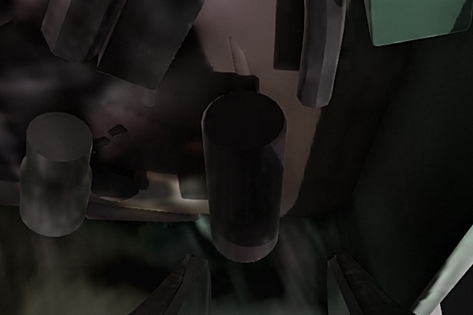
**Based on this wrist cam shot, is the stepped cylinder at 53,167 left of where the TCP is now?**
Yes.

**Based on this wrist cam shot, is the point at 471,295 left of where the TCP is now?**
No.

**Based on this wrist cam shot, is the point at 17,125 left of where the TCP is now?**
Yes.

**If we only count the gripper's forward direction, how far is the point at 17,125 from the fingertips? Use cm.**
Looking down the gripper's axis, the fingertips are behind the point at 17,125 by 2.5 centimetres.

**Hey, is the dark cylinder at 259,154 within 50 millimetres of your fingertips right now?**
Yes.

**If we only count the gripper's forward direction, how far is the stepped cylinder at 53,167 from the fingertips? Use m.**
For the fingertips to be even with the stepped cylinder at 53,167, the arm must advance 0.008 metres.

